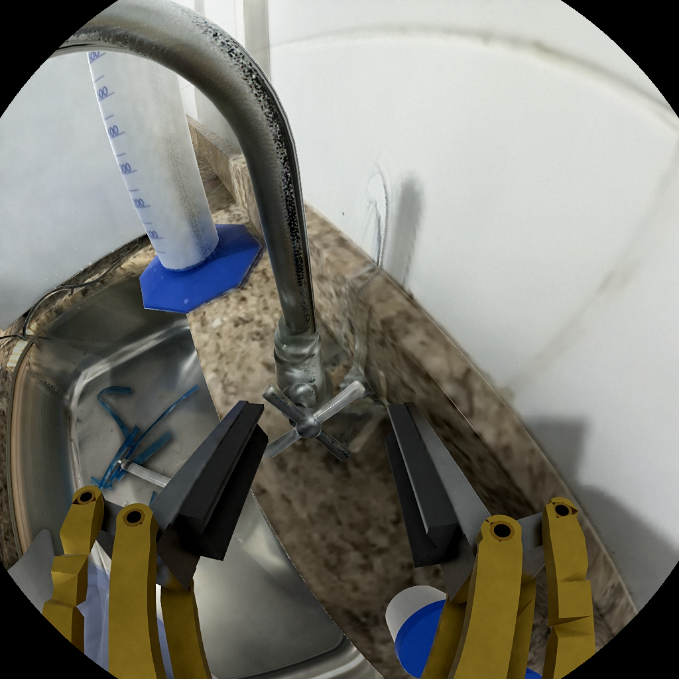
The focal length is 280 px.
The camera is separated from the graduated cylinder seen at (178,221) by 8.0 inches.
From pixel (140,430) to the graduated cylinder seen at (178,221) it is 12.0 inches.
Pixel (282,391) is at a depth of 6.2 inches.
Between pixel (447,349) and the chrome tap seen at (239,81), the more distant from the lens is pixel (447,349).
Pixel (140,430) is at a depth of 12.7 inches.
